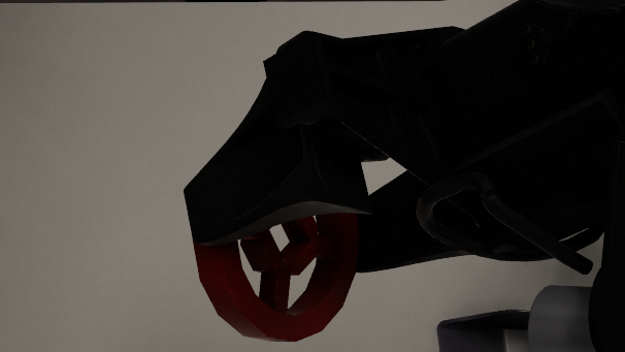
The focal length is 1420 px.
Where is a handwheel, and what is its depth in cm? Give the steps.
Location: (218, 259)
Endpoints: (277, 246), (297, 341)
Span in the image = √((297 - 277)² + (341 - 246)²) = 97 px
Actual span ≈ 3.4 cm
Distance from the camera = focal length · actual span / span in the image = 1420 · 3.4 / 97 = 49.8 cm
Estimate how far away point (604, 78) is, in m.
0.388
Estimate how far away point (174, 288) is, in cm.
70.8
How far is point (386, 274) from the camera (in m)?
0.712
